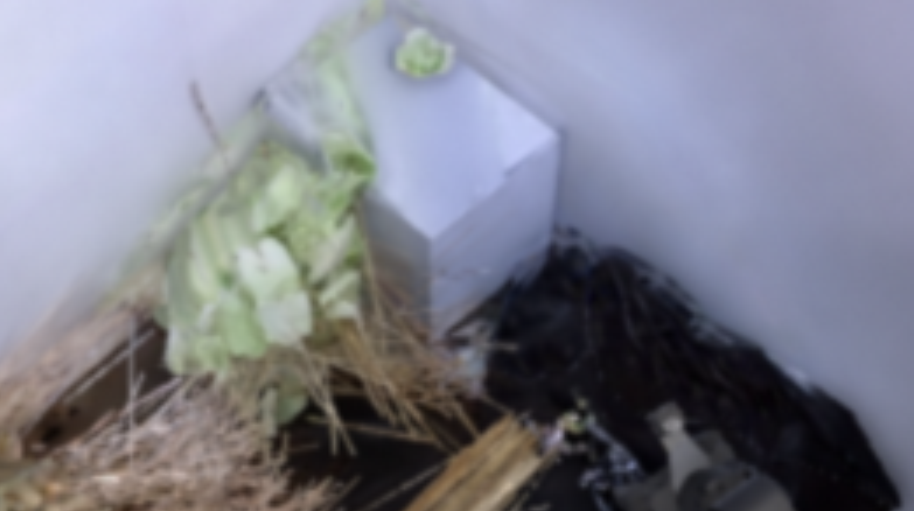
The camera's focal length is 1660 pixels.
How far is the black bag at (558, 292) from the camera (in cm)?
189.4
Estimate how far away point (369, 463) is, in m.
1.758
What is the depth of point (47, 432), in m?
1.751
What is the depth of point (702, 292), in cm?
177.4
